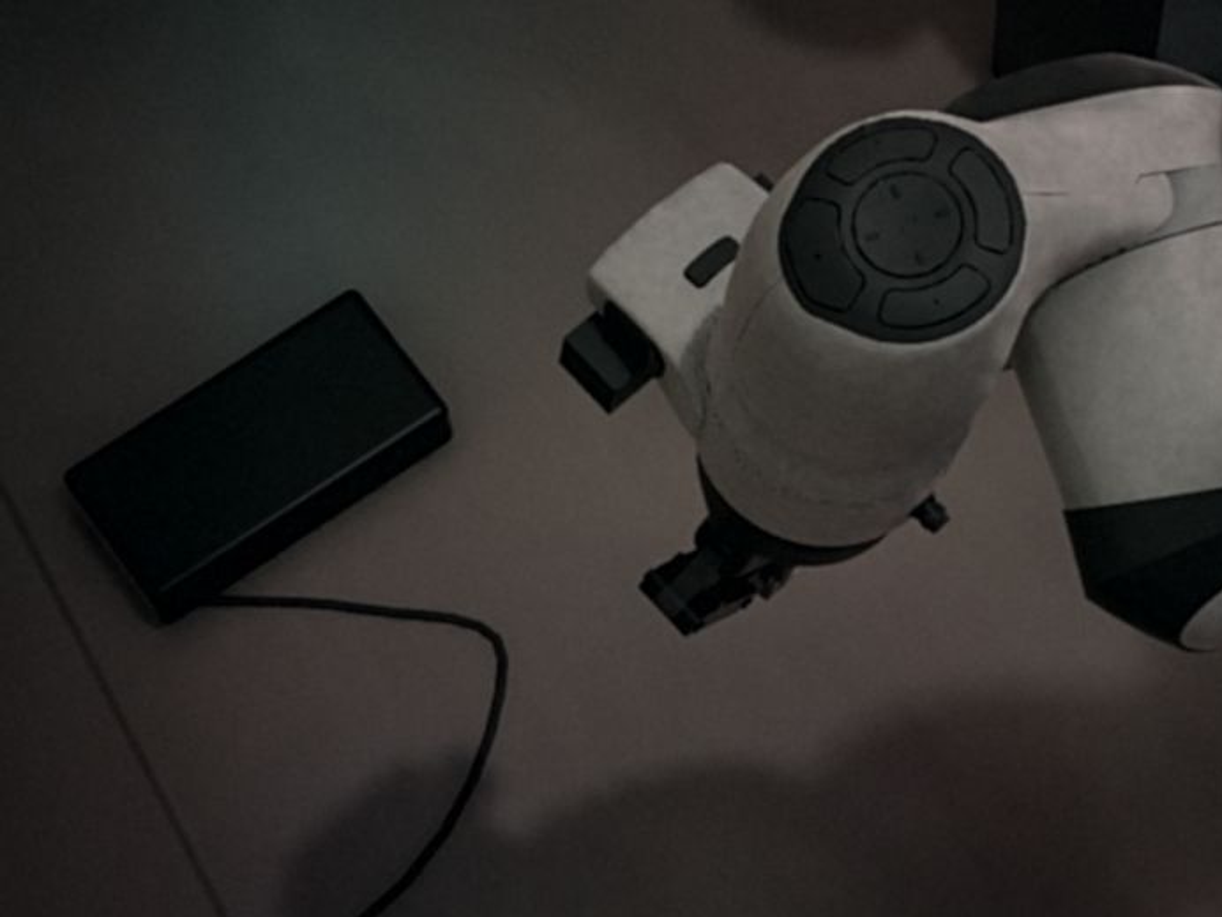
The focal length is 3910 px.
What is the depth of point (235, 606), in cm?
199.0
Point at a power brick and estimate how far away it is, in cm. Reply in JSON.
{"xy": [294, 407], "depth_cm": 199.2}
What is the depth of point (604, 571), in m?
2.003
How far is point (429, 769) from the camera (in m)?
1.961
